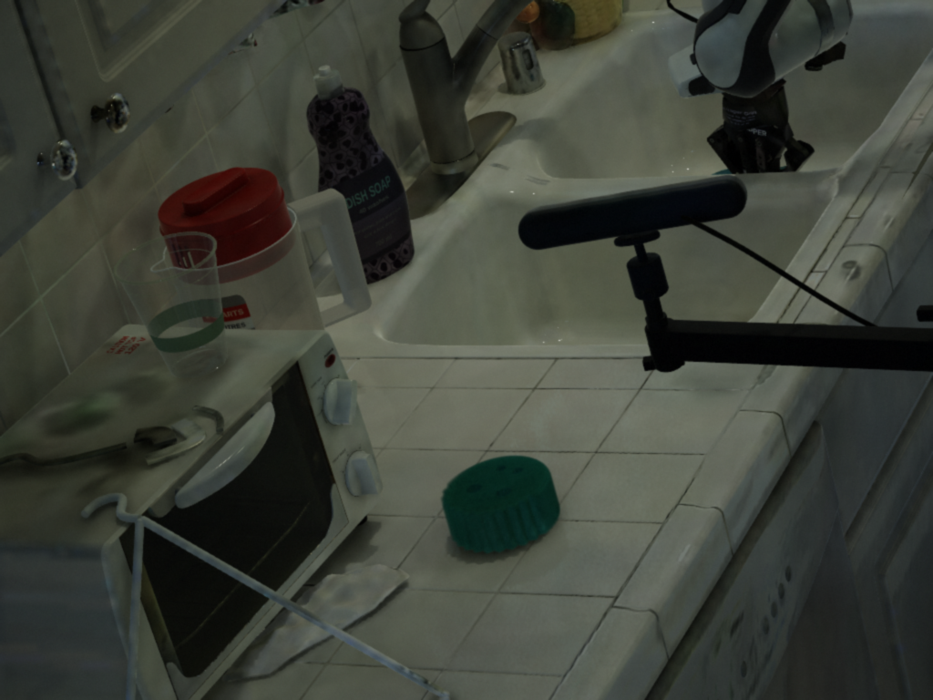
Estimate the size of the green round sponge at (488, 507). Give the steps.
Actual size ≈ 10.1 cm
Opposite edges: (445, 520), (555, 488)
Size in the image = sqrt((555 - 445)^2 + (520 - 488)^2) = 115 px
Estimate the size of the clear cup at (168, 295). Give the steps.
Actual size ≈ 12.5 cm
Opposite edges: (162, 236), (177, 377)
Size in the image = sqrt((177 - 162)^2 + (377 - 236)^2) = 142 px
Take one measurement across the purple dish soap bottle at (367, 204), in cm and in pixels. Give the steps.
Actual size ≈ 22.5 cm
Opposite edges: (314, 82), (397, 271)
Size in the image = sqrt((397 - 314)^2 + (271 - 82)^2) = 206 px
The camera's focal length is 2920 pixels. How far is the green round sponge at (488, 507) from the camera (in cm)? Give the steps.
Depth = focal length * actual size / size in the image = 2920 * 10.1 / 115 = 256.5 cm
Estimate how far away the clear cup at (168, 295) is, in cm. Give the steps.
Depth = focal length * actual size / size in the image = 2920 * 12.5 / 142 = 257.0 cm
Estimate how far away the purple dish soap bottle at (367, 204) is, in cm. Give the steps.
Depth = focal length * actual size / size in the image = 2920 * 22.5 / 206 = 318.9 cm
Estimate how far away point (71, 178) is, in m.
2.235
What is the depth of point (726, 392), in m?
2.707
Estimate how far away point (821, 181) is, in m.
3.106
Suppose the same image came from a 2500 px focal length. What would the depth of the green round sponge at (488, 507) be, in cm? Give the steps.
Depth = focal length * actual size / size in the image = 2500 * 10.1 / 115 = 219.6 cm
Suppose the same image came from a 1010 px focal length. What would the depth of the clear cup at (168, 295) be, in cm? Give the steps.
Depth = focal length * actual size / size in the image = 1010 * 12.5 / 142 = 88.9 cm
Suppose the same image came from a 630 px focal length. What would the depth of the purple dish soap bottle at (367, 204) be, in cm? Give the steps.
Depth = focal length * actual size / size in the image = 630 * 22.5 / 206 = 68.8 cm
